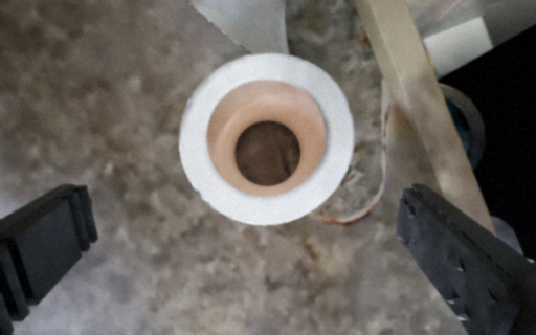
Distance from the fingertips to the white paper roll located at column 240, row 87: 6.4 centimetres.
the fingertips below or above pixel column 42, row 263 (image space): Above.
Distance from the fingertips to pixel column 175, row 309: 17.3 centimetres.
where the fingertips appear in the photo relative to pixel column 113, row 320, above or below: Above.
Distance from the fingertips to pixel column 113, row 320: 19.7 centimetres.
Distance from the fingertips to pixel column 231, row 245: 14.5 centimetres.
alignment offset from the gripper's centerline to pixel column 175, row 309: Left by 6.0 centimetres, down by 13.1 centimetres.
